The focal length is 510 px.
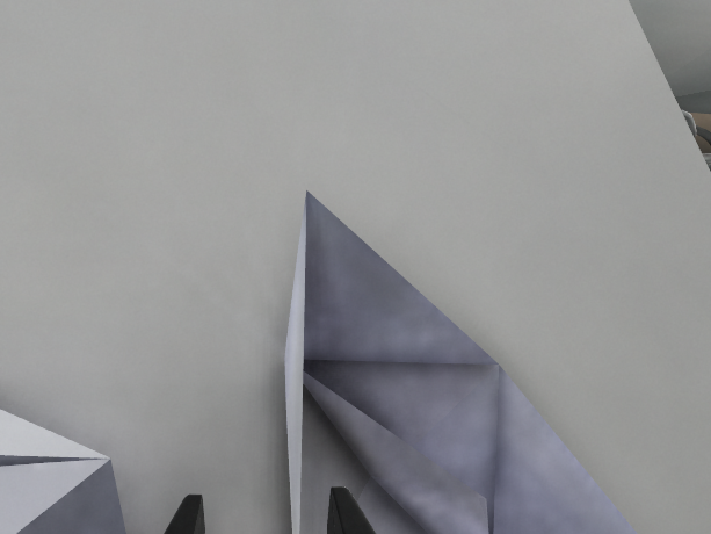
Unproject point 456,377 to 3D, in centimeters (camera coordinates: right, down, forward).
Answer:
(3.4, 3.9, 18.7)

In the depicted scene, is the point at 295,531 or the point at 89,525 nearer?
the point at 89,525

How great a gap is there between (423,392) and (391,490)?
0.03m

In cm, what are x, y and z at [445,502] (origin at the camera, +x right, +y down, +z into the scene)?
(2.4, 6.6, 14.7)

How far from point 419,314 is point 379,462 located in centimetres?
4.8

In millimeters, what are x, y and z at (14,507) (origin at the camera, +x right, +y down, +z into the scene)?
(-62, 45, 83)

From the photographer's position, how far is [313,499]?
0.493ft

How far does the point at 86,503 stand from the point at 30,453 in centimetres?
1.5

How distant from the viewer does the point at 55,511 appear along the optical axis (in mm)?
87

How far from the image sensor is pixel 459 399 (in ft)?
0.61

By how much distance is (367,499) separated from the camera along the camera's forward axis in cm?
16.5

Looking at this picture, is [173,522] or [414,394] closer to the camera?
[173,522]

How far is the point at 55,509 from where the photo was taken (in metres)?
0.09

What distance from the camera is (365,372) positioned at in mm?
180

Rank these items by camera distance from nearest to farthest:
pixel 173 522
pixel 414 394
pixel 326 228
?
pixel 173 522, pixel 326 228, pixel 414 394

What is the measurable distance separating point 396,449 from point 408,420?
30 mm

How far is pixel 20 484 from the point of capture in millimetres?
86

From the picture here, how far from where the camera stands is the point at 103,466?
0.313 ft

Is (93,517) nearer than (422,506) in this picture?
Yes

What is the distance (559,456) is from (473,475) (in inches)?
1.12

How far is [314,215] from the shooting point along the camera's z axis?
0.13m

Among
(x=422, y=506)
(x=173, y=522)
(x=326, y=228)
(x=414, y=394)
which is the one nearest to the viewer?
(x=173, y=522)

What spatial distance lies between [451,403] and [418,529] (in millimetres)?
43
